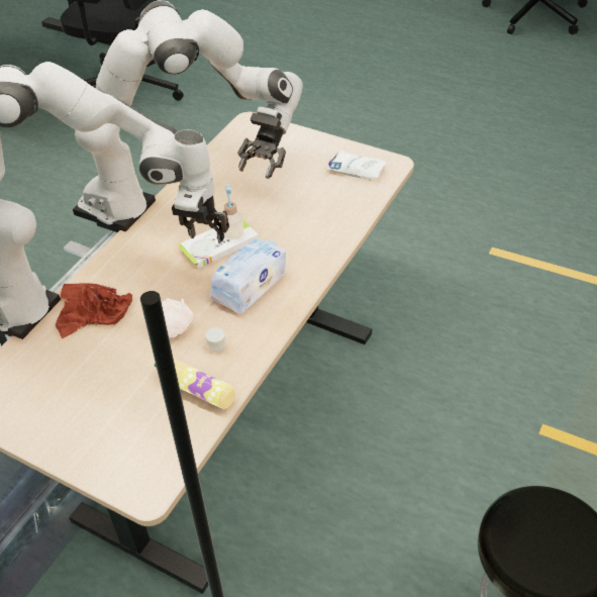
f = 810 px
### Which of the spot at <226, 219> and the white pouch at <340, 165> is the camera farther from?
A: the spot at <226, 219>
B: the white pouch at <340, 165>
B: the white pouch at <340, 165>

### Which is farther out, the spot at <90, 524> or the brown cloth at <105, 309>?
A: the spot at <90, 524>
B: the brown cloth at <105, 309>
A: the spot at <90, 524>

### Please tell me the depth of the spot at <221, 32> as seen from the camera.
A: 3.90 m
B: 6.90 m
C: 2.21 m
D: 1.25 m
C: 2.21 m

### Any idea how far the white pouch at <340, 165> is from the spot at <90, 524>?
A: 2.10 m
B: 1.45 m
B: 1.45 m

